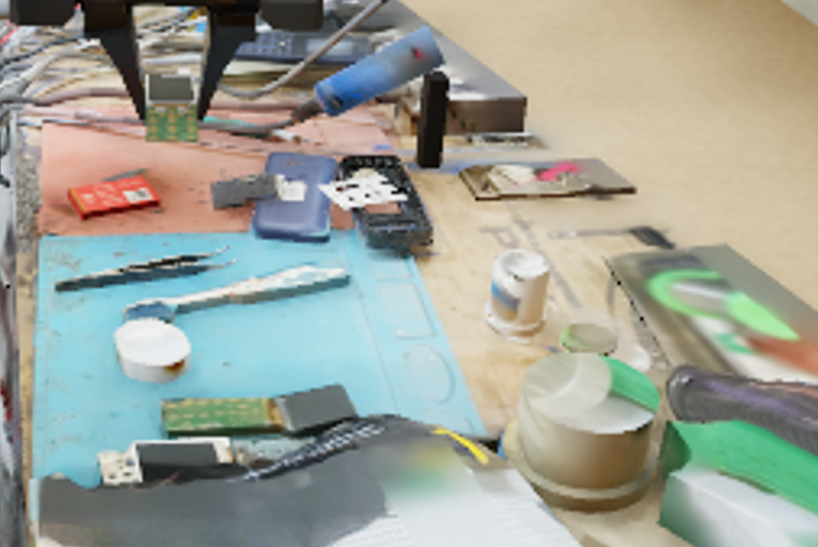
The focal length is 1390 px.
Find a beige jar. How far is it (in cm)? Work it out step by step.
Location: (580, 451)
Edge pixels: (576, 511), (583, 353)
Size in the image = sqrt((583 - 576)**2 + (511 - 353)**2) = 158 px
Actual size ~ 8.4 cm
Distance from the camera = focal length * actual size / size in the image = 1390 * 8.4 / 158 = 73.9 cm
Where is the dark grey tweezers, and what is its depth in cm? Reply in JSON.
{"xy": [156, 267], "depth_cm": 84.1}
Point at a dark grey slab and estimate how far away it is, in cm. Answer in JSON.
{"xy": [421, 538], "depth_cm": 62.4}
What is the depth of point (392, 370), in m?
0.775
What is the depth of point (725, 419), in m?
0.729
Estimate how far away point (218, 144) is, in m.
0.998
